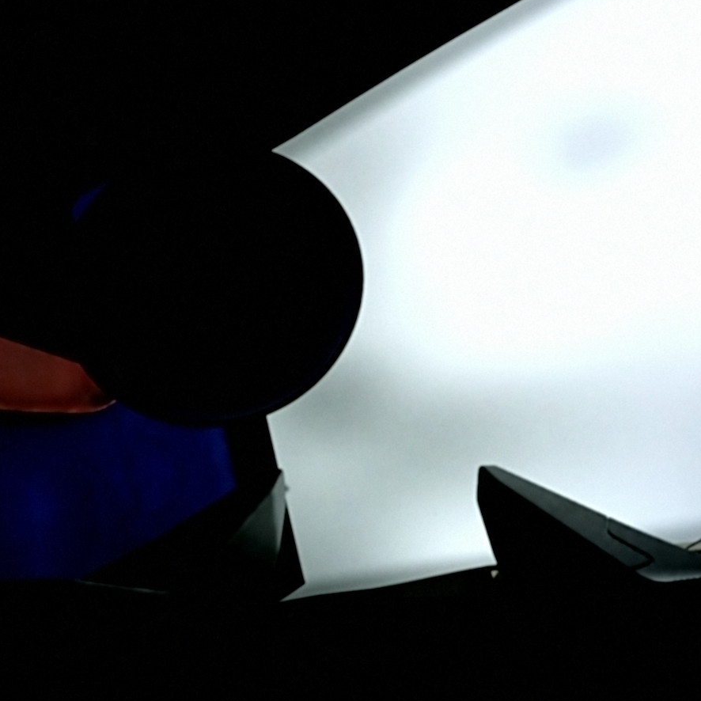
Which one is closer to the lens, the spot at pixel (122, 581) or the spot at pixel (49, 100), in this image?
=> The spot at pixel (122, 581)
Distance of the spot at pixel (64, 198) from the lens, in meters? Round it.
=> Approximately 0.18 metres
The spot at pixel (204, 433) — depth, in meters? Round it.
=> Approximately 0.47 metres
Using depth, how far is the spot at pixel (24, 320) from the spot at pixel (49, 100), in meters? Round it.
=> Approximately 0.10 metres
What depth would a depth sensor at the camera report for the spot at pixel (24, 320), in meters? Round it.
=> Approximately 0.19 metres
